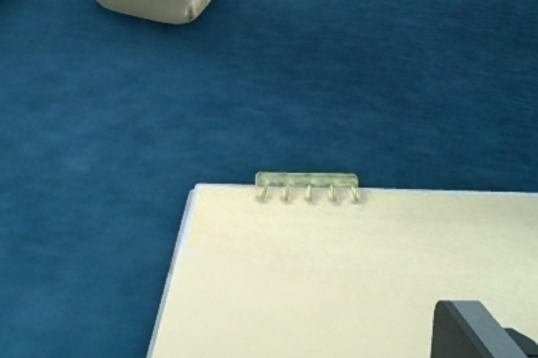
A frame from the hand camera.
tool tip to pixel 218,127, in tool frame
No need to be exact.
0 inches to the right, 0 inches up and 8 inches forward, relative to the hand.

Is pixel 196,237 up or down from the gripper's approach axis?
In the tool frame, the vertical direction toward pixel 196,237 is down.

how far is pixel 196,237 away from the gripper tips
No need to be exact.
It measures 5 inches.

